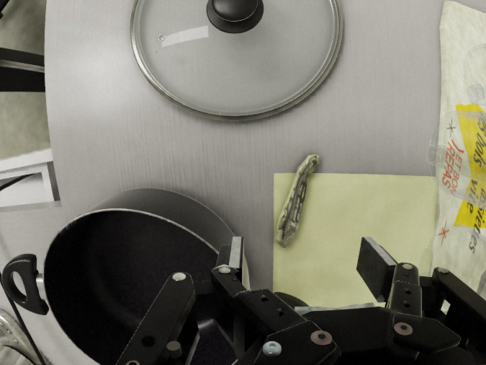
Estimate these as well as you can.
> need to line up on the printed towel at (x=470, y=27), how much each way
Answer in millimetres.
Right 286 millimeters, up 242 millimeters
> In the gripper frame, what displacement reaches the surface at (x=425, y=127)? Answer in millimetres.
Right 199 millimeters, up 81 millimeters, forward 176 millimeters
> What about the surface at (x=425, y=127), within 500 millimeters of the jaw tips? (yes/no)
Yes
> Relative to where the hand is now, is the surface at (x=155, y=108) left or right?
Left
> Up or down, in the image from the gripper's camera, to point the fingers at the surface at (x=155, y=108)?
Up
